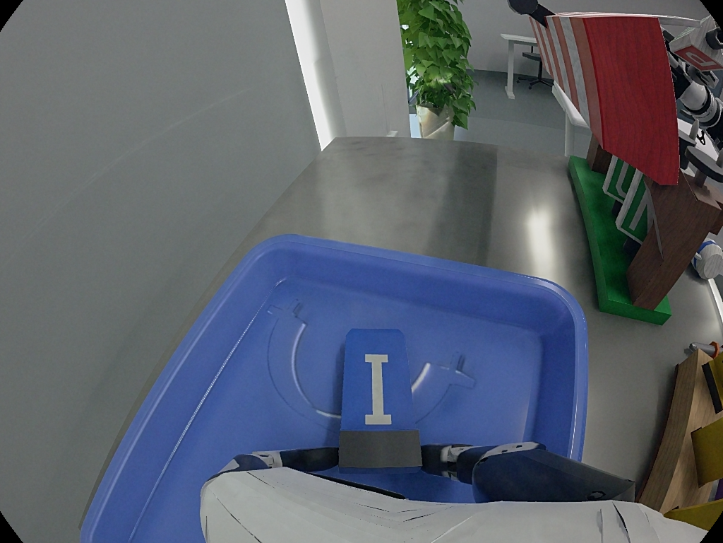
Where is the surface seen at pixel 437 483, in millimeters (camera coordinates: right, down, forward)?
(41, 115, 131)

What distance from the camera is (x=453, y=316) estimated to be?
0.664ft

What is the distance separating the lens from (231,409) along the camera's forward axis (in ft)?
0.580

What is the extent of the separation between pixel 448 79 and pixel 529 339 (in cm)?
177.8

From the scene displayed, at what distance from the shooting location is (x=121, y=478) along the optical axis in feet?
0.389

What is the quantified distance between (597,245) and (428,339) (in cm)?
17.6

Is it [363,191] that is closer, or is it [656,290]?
[656,290]

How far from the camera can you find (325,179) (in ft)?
1.184

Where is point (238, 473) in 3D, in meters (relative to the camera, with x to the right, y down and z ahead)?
(-0.026, 0.043, 0.050)

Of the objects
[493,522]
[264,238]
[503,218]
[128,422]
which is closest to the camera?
[493,522]

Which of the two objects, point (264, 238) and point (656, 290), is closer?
point (656, 290)

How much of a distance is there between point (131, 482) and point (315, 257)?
0.224 m

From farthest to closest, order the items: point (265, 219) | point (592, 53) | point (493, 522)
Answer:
point (265, 219) → point (592, 53) → point (493, 522)

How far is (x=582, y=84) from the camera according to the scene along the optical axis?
0.353ft

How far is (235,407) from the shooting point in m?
0.178

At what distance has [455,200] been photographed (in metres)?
0.295

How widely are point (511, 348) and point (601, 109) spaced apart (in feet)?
0.501

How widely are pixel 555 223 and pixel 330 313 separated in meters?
0.233

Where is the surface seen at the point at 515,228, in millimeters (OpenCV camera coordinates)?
(145, -41, 255)

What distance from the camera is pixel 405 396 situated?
14.3cm

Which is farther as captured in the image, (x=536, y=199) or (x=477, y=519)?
(x=536, y=199)

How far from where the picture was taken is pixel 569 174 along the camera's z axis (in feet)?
1.001

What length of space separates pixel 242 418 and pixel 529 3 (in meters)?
0.355
